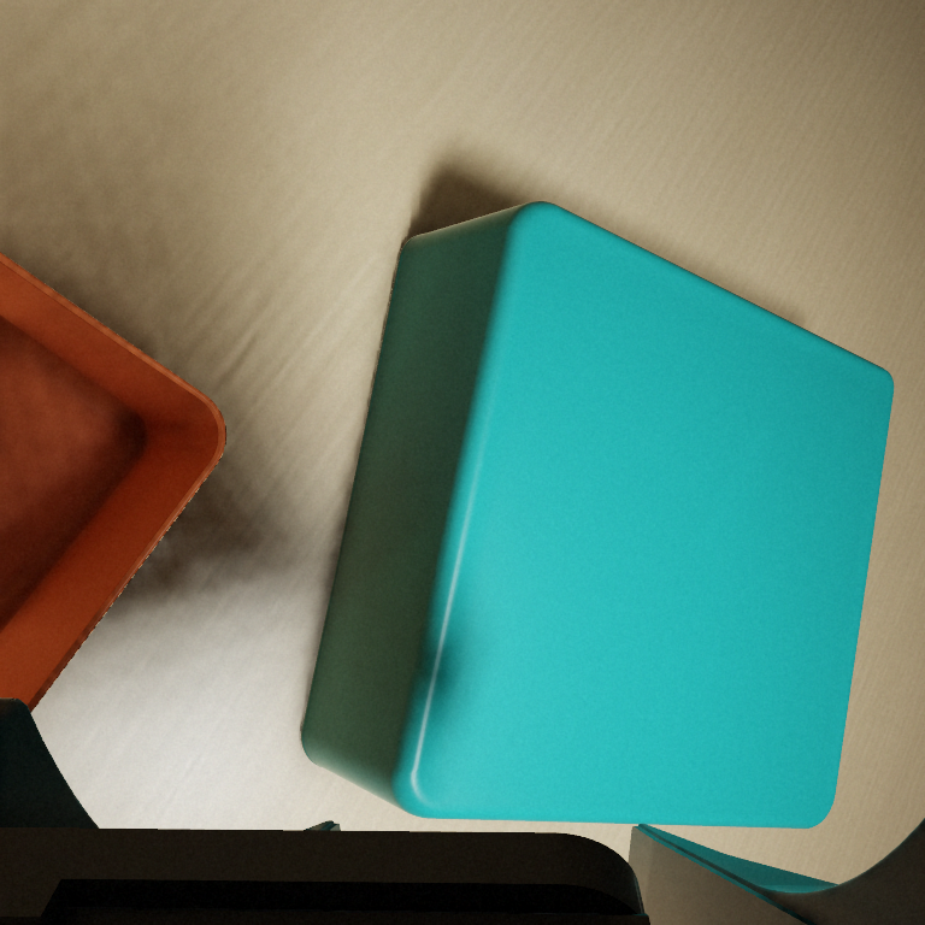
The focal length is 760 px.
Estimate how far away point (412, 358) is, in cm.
25.2
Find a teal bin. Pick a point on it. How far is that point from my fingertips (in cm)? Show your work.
Where the fingertips would meet: at (485, 842), depth ≈ 15.0 cm
Teal bin: at (549, 439), depth ≈ 22.7 cm
Forward = object depth - fingertip depth = 22.7 - 15.0 = 7.7 cm
Right of the fingertips ≈ 2.1 cm
Down from the fingertips ≈ -8.2 cm
Distance = √(forward² + right² + down²) = √(7.7² + 2.1² + (-8.2)²) = 11.4 cm
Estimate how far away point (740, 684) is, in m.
0.264
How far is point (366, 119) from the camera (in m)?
0.273
